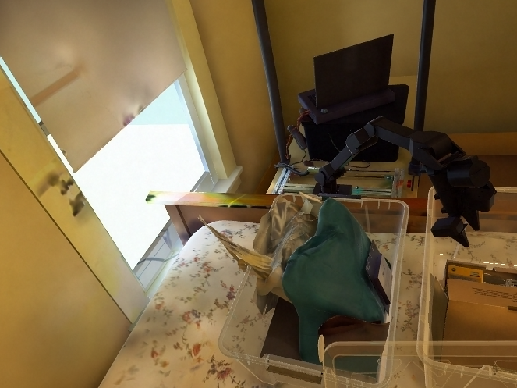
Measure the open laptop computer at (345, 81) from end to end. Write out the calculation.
Real size ≈ 41.9 cm
Endpoints: (297, 96), (390, 68)
Apparent size = √((390 − 297)² + (96 − 68)²) = 97 px
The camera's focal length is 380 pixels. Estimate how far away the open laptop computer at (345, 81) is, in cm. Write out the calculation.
Distance from the camera = focal length × real size / apparent size = 380 × 41.9 / 97 = 164.1 cm
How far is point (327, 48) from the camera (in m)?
2.514
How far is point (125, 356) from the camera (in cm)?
120.3
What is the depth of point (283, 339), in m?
1.086
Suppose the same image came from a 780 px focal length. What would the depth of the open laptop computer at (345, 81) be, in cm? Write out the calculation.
Distance from the camera = focal length × real size / apparent size = 780 × 41.9 / 97 = 336.9 cm
